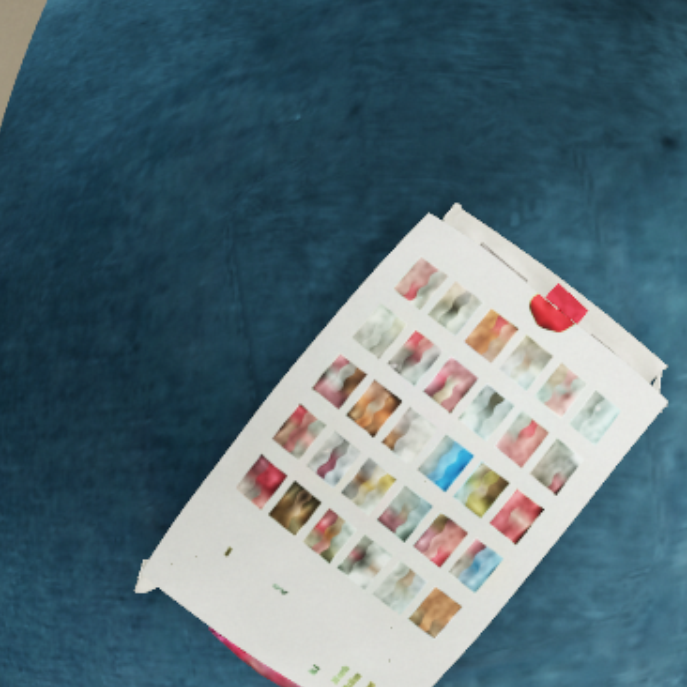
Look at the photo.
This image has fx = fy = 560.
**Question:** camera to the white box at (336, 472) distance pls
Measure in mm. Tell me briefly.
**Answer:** The camera is separated from the white box at (336, 472) by 162mm.

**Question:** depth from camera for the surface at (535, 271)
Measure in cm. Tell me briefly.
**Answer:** The surface at (535, 271) is at a depth of 17.8cm.

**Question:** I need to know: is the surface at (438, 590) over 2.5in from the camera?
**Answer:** yes

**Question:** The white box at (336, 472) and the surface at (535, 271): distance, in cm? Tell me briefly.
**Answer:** The straight-line distance between the white box at (336, 472) and the surface at (535, 271) is 9.2cm.

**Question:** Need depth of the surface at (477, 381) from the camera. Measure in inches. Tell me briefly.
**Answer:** From the viewpoint of this photo, the surface at (477, 381) is 6.3in away.

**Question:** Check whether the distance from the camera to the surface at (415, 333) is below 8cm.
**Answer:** no

